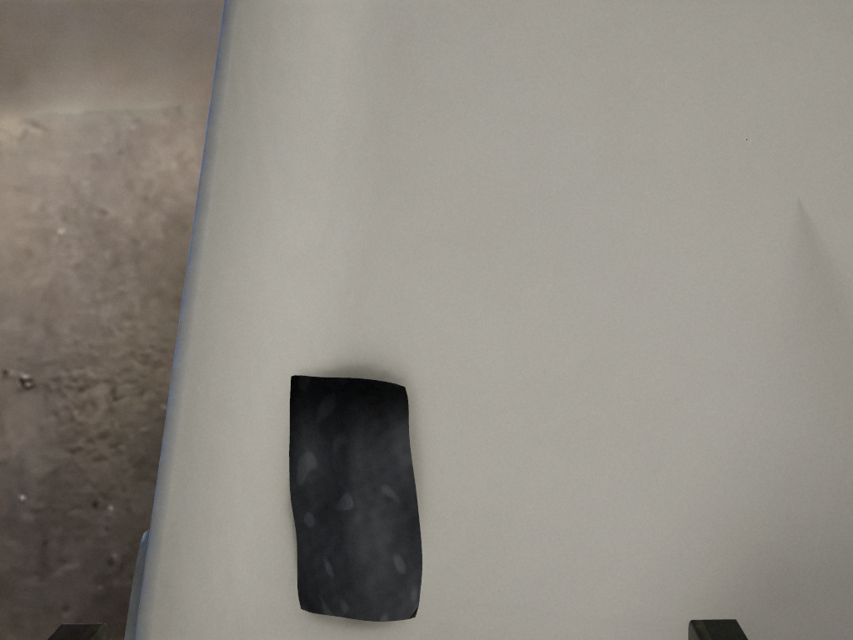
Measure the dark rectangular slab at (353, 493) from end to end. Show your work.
True span ≈ 6.3 cm
Edges: (344, 377), (363, 620)
Span in the image = sqrt((363 - 344)^2 + (620 - 377)^2) = 244 px
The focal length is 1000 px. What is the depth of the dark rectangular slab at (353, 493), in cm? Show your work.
Distance from the camera = focal length * true span / span in the image = 1000 * 6.3 / 244 = 25.8 cm
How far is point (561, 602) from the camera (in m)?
0.260
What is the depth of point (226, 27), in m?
0.282
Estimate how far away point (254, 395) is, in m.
0.267
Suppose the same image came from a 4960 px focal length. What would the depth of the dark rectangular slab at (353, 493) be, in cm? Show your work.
Distance from the camera = focal length * true span / span in the image = 4960 * 6.3 / 244 = 128.1 cm
